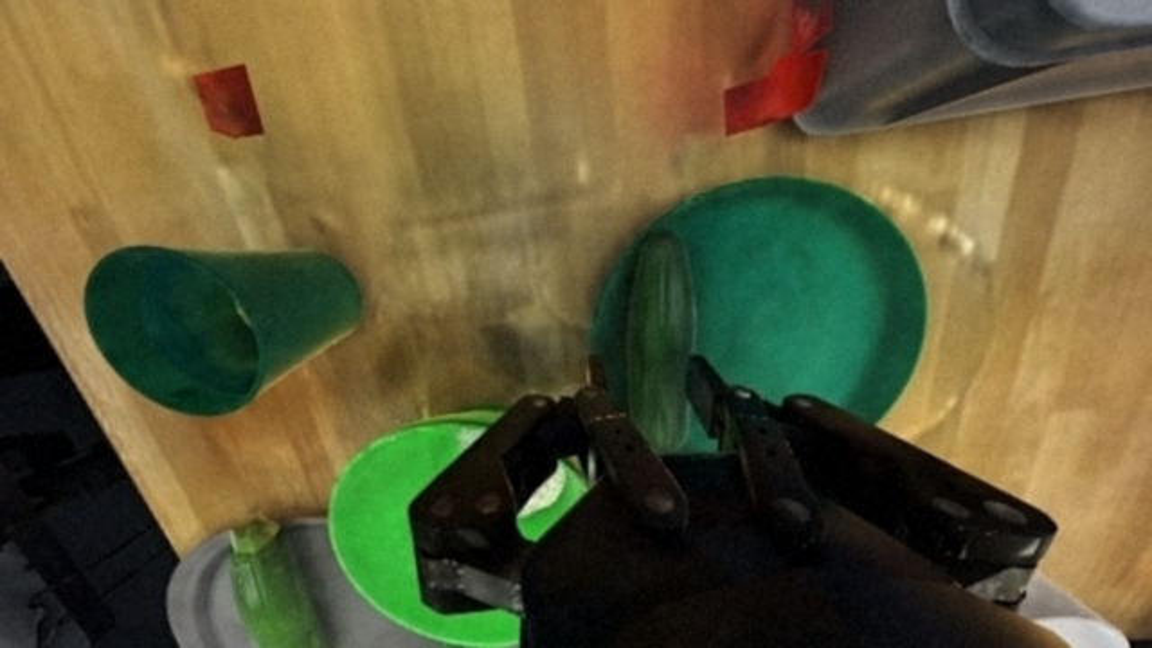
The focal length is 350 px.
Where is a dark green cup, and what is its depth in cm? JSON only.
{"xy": [159, 333], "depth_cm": 16.8}
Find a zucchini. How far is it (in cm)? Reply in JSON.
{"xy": [252, 553], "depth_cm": 24.5}
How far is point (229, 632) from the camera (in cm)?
32.9
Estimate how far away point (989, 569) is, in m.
0.071
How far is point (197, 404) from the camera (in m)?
0.161
